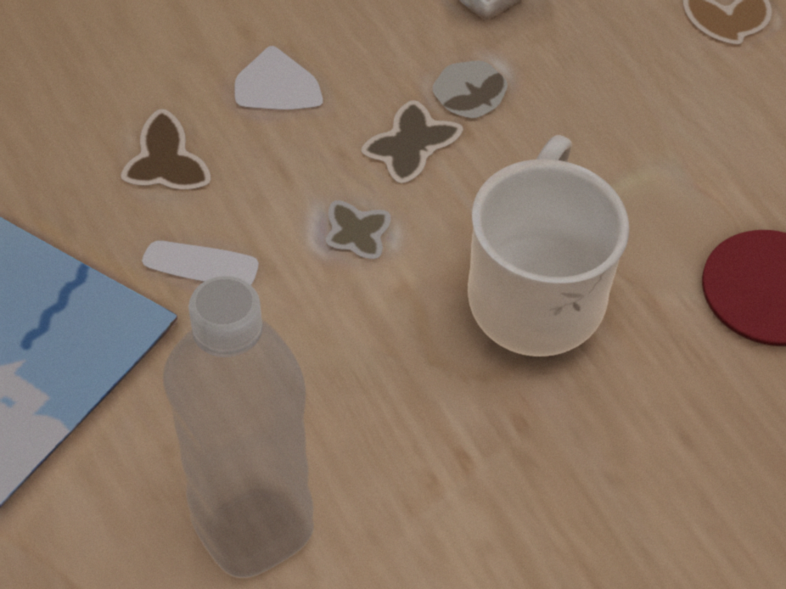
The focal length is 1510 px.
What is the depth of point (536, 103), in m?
1.075
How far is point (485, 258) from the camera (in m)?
0.879
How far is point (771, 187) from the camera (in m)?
1.042
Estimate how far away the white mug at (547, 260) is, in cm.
92.9
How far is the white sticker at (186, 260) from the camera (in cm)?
100.2
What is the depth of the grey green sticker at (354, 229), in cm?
100.7
